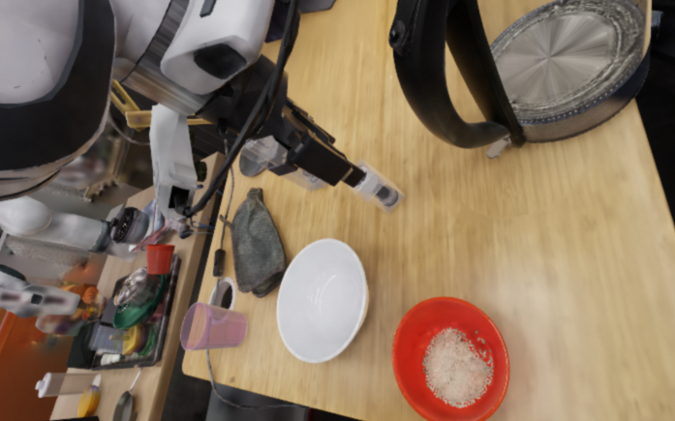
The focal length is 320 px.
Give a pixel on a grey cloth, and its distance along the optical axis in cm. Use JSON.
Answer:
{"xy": [256, 223], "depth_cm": 62.0}

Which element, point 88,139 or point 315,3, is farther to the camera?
point 315,3

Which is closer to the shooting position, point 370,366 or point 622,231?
point 622,231

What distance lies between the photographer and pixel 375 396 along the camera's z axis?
1.221 feet

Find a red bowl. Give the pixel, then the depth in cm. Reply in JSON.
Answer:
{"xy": [438, 315], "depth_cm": 33.2}

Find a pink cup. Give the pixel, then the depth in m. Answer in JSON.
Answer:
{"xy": [233, 328], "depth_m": 0.541}

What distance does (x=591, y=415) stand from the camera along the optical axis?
0.815ft

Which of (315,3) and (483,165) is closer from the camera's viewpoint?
(483,165)

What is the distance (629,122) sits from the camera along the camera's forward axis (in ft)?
0.98

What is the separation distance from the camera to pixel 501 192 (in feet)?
1.18

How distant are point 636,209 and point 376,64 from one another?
0.45 m

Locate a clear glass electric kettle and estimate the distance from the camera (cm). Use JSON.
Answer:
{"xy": [533, 75], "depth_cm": 26.6}

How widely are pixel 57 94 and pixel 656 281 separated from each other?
0.41 m

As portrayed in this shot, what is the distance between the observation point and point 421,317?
0.33 meters

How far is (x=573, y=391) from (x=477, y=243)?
155 mm

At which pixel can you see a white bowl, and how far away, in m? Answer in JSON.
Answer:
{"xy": [337, 298], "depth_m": 0.452}

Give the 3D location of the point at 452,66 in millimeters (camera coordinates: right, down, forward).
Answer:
(170, -212, 468)

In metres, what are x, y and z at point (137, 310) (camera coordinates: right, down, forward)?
(-0.585, 0.292, 0.963)

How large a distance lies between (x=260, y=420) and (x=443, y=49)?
167.4 cm

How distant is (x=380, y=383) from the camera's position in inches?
14.71

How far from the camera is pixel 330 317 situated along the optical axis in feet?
1.47

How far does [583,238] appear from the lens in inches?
11.52
